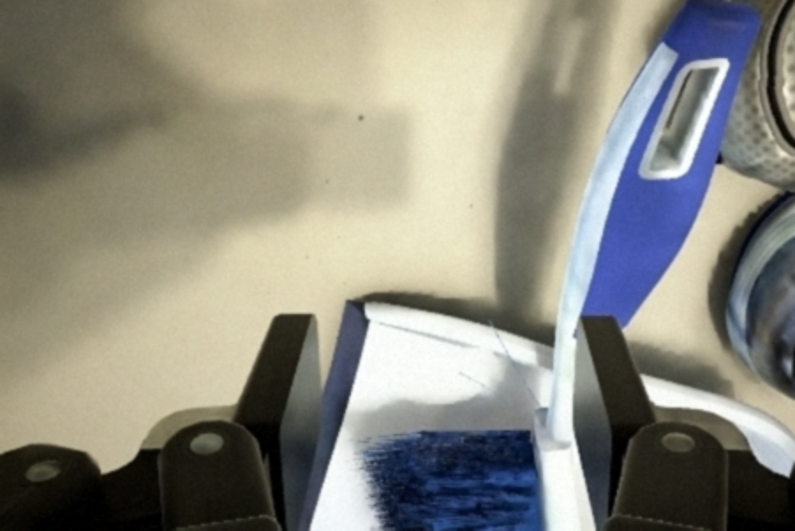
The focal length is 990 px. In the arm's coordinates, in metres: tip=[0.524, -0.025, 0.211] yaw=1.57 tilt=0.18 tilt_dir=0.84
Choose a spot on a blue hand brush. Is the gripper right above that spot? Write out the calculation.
Blue hand brush: at (496, 478)
Where the gripper would land: (383, 81)
Offset right in the image ≈ 0.028 m
Offset up in the image ≈ -0.112 m
Image right, in the arm's axes = (cos(yaw), sin(yaw)) = (cos(1.57), sin(1.57)) = (0.001, 1.000)
Image up, in the arm's axes = (-sin(yaw), cos(yaw)) = (-1.000, 0.001)
Move = offset right · image right + offset up · image up = 0.028 · (0.001, 1.000) + (-0.112) · (-1.000, 0.001) = (0.112, 0.028) m
Target = tip + move = (0.524, -0.025) + (0.112, 0.028) = (0.636, 0.003) m
Length of the move = √(0.112² + 0.028²) = 0.115 m
Lined up (within 0.02 m)? 0.115 ≥ 0.02, so no
